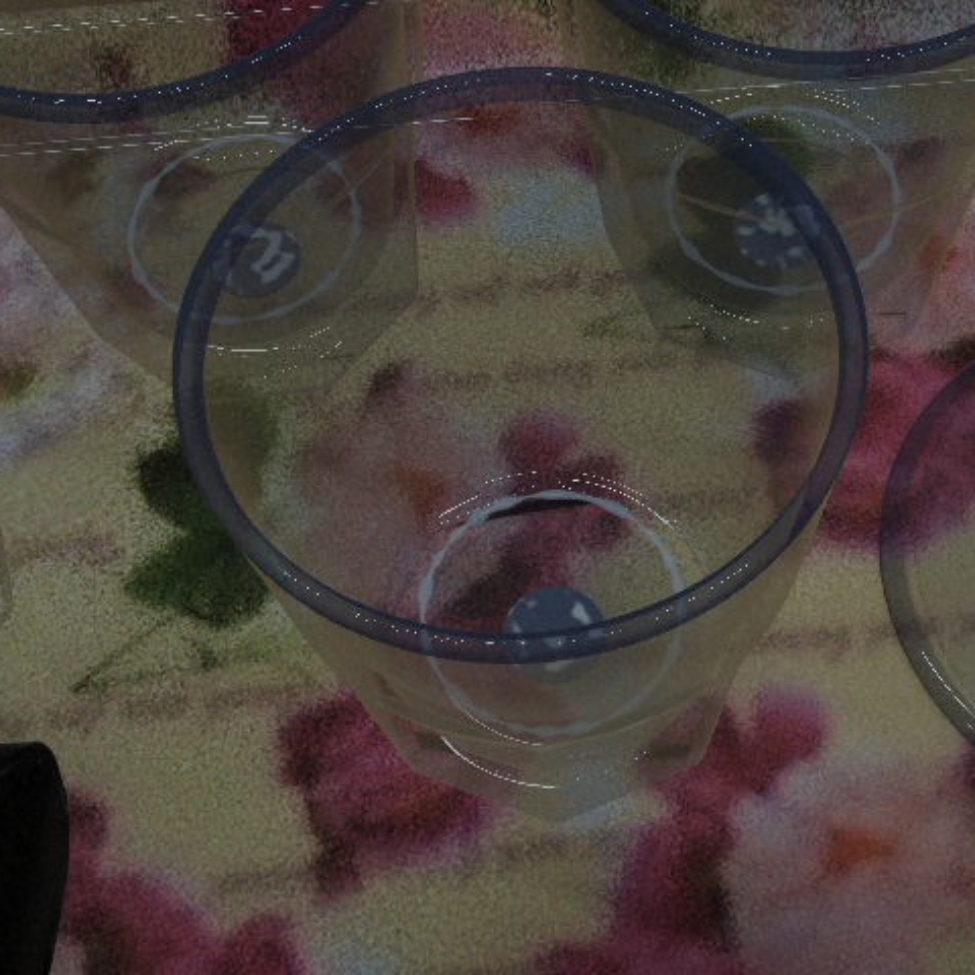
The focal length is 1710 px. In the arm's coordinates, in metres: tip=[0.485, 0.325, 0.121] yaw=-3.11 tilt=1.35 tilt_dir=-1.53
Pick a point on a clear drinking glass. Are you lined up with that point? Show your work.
Clear drinking glass: pixel (596, 287)
Going straight down, the gripper lands at: (571, 909)
Gap right in the image ≈ 0.006 m
Gap up in the image ≈ 0.059 m
Image right, in the arm's axes = (cos(yaw), sin(yaw)) = (cos(-3.11), sin(-3.11)) = (-1.000, -0.032)
Image up, in the arm's axes = (-sin(yaw), cos(yaw)) = (0.032, -1.000)
Move = gap right × image right + gap up × image up = 0.006 × (-1.000, -0.032) + 0.059 × (0.032, -1.000) = (-0.004, -0.059) m
Target = tip + move = (0.485, 0.325) + (-0.004, -0.059) = (0.481, 0.266) m
Distance to move = √((-0.004)² + (-0.059)²) = 0.059 m
Lined up (within 0.02 m)? 0.059 ≥ 0.02, so no
